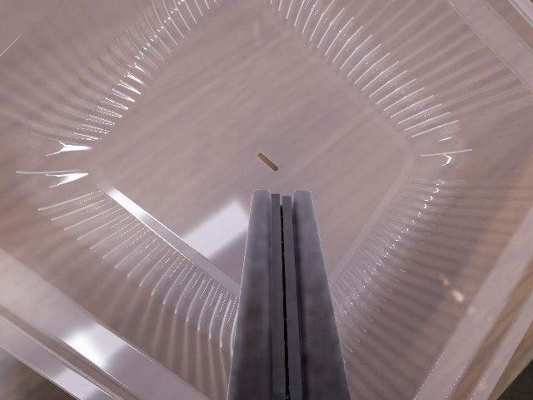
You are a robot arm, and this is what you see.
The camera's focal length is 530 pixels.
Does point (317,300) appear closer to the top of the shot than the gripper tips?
No.

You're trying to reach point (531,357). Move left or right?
Easy: right.

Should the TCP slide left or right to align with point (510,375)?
Easy: right.

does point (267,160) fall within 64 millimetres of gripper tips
Yes.

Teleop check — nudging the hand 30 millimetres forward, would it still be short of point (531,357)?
No.

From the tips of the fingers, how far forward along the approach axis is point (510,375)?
That'd be 13 millimetres.

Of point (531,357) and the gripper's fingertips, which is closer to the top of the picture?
The gripper's fingertips are closer to the top edge than point (531,357).

